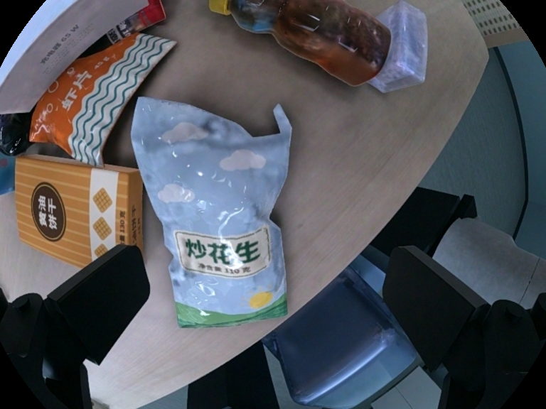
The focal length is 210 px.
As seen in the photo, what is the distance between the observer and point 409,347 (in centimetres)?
25.4

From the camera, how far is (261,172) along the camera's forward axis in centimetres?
12.4

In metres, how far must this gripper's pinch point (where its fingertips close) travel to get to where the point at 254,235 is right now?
0.063

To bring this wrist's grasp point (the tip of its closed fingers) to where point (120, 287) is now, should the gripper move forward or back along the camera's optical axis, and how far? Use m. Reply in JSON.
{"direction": "back", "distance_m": 0.021}

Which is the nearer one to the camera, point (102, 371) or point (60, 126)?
point (60, 126)

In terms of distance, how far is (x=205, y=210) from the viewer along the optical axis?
0.391 feet

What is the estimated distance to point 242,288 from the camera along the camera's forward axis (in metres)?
0.138

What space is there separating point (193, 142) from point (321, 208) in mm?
117

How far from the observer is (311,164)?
0.169m

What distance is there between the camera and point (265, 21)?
10.7 cm

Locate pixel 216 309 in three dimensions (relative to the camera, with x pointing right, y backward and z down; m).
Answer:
(-0.045, -0.149, 0.084)

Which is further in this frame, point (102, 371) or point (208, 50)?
point (102, 371)

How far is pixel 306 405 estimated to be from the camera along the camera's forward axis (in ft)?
0.733

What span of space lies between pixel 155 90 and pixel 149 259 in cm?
14.1

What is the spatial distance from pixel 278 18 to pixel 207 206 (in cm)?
13.5

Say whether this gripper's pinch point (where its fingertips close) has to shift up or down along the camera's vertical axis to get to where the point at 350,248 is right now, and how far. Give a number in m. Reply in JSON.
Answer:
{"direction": "down", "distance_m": 0.021}

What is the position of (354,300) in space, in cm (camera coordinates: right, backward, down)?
(13.7, -31.2, 16.2)

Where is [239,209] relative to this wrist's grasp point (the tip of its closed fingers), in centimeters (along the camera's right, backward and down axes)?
(-1.5, -4.5, -1.9)

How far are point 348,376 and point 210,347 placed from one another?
20.3cm

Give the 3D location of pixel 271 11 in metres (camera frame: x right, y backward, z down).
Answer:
(-0.001, -0.098, -0.129)

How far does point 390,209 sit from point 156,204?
21.4 centimetres

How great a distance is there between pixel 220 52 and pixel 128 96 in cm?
7.8

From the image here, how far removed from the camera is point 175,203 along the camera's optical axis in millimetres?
121

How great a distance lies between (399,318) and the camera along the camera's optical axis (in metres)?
0.051

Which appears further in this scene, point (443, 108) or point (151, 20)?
point (443, 108)
